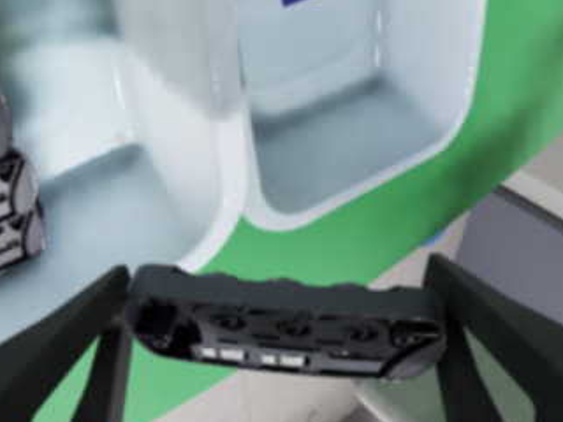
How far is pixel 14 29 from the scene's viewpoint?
16.5 cm

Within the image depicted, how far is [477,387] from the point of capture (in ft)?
0.318

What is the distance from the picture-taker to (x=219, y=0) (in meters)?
0.145

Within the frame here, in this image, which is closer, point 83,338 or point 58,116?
point 83,338

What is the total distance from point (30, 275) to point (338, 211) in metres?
0.293

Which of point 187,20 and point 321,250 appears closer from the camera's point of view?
point 187,20

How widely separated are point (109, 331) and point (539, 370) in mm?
101

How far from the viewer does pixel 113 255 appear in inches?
7.72

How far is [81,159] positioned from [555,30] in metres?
0.759

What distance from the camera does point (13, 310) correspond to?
17.0cm

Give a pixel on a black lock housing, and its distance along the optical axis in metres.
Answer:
(171, 303), 0.119 metres

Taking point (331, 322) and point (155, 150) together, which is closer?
point (331, 322)

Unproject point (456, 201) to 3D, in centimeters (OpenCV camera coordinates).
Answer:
(26.1, -1.5, 61.2)

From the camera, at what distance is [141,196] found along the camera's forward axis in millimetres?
223

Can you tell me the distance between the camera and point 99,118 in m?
0.216

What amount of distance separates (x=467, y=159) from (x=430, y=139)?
301mm

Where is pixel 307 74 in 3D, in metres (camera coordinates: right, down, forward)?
(0.019, -0.097, 0.299)

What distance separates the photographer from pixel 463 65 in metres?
0.289
